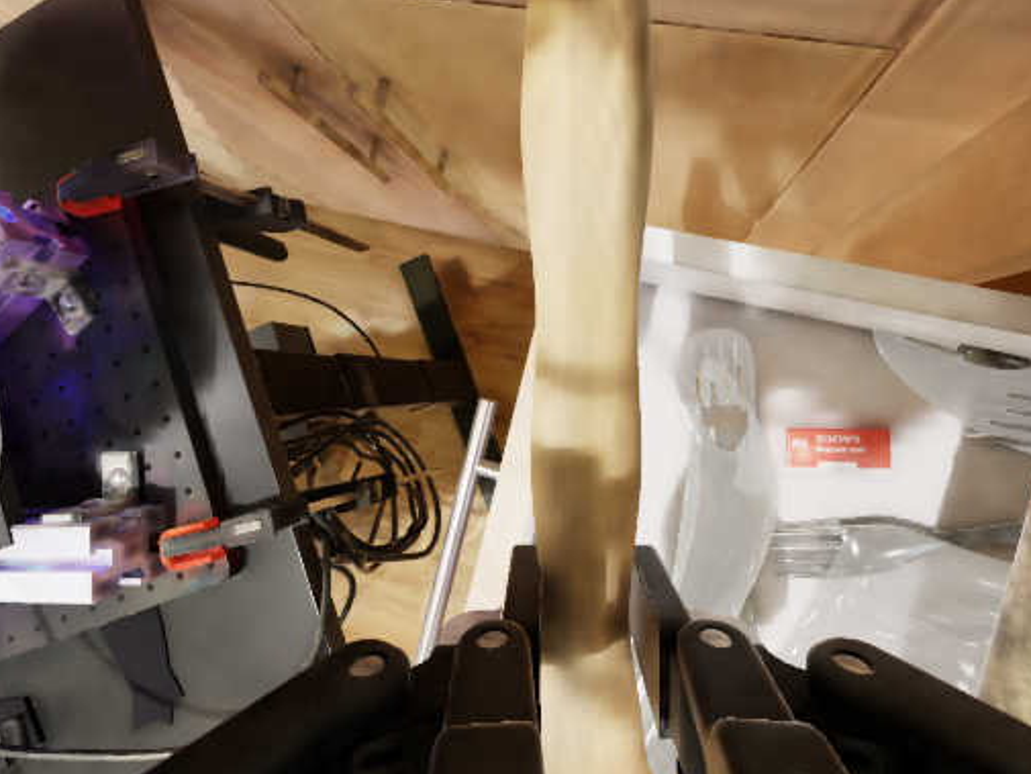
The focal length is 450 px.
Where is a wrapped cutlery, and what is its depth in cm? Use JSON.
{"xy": [983, 391], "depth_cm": 23.2}
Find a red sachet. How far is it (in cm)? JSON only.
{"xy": [827, 458], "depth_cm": 24.6}
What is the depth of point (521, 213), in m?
0.683
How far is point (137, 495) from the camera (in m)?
0.302
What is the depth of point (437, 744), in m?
0.048
